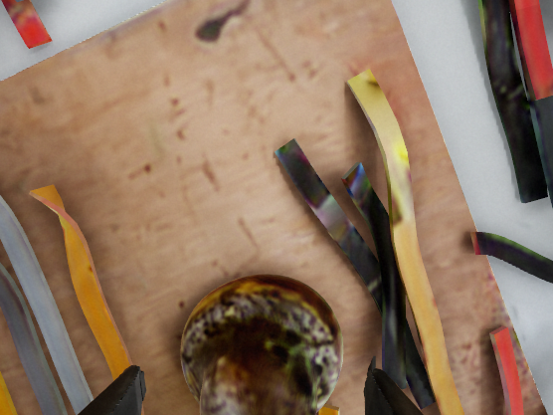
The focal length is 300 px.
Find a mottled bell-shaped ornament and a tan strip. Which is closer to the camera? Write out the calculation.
Mottled bell-shaped ornament: at (264, 366), depth: about 8.4 cm
Tan strip: at (448, 407), depth: about 11.8 cm
Comparison: 8.4 < 11.8
Closer to the camera: mottled bell-shaped ornament
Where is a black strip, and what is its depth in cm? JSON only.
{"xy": [526, 262], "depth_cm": 12.2}
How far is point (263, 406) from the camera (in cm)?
7.9
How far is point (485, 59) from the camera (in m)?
0.116
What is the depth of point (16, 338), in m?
0.121
